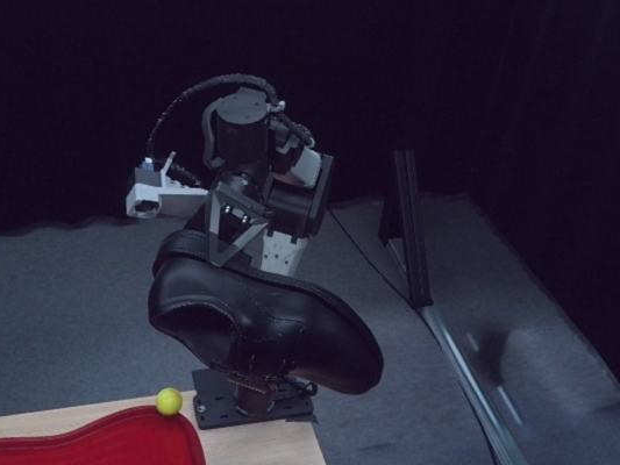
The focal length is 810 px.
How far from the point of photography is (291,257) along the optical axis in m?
1.23

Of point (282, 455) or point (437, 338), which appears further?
point (437, 338)

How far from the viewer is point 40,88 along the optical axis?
249.2cm

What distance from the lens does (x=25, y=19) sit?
2.37 m

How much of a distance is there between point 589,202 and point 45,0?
173.9cm

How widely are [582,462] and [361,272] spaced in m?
0.95

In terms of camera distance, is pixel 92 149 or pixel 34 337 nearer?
pixel 34 337

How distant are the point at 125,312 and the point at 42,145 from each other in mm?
618

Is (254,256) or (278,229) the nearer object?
(278,229)

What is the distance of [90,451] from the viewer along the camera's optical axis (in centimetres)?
86.7

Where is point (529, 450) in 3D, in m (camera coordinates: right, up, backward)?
(0.609, -0.604, -2.253)

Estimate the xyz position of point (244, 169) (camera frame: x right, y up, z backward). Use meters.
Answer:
(-0.075, 0.073, -0.929)

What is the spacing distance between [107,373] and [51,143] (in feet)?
2.62

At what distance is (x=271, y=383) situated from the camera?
126.8 cm

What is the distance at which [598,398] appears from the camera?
8.021ft

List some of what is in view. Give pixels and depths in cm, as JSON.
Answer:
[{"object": "black shoe", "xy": [194, 303], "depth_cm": 77.7}]

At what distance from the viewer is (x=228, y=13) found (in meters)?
2.55

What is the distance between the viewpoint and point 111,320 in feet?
8.17
